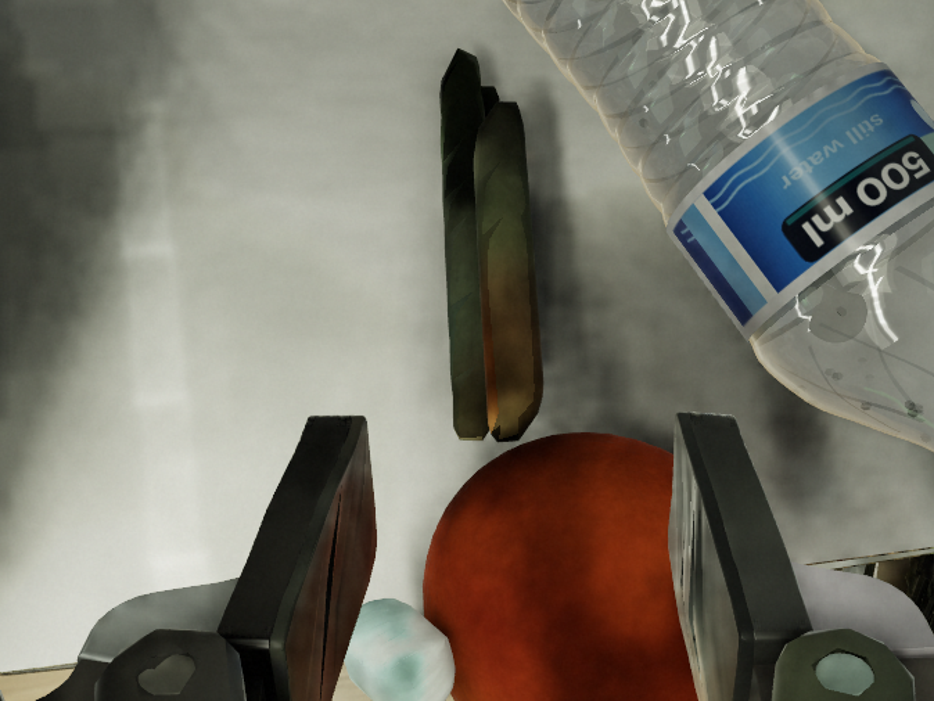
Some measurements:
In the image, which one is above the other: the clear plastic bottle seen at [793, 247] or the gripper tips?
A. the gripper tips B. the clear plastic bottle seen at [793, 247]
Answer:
B. the clear plastic bottle seen at [793, 247]
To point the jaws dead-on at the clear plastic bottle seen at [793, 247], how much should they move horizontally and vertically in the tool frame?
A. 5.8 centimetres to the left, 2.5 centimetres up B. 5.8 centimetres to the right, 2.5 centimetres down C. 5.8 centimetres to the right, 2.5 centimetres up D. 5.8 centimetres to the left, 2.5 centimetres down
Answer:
B. 5.8 centimetres to the right, 2.5 centimetres down
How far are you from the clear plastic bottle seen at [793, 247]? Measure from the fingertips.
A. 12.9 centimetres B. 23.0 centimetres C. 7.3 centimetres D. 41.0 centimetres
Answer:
A. 12.9 centimetres
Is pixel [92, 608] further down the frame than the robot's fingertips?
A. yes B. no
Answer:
A. yes
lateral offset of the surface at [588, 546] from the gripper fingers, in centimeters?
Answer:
1.2 centimetres to the right
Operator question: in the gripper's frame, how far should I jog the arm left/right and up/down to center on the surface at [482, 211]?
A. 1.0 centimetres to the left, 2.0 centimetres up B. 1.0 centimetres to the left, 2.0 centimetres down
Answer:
B. 1.0 centimetres to the left, 2.0 centimetres down
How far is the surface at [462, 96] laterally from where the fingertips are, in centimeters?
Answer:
1.6 centimetres to the left
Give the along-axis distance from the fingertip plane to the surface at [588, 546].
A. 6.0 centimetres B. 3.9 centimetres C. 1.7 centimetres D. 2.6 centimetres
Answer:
A. 6.0 centimetres
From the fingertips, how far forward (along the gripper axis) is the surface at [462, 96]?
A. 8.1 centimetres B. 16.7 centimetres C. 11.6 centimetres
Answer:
B. 16.7 centimetres
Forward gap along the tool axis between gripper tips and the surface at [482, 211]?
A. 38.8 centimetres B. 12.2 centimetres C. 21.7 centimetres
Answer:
B. 12.2 centimetres
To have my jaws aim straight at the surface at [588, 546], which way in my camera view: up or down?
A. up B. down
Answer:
B. down
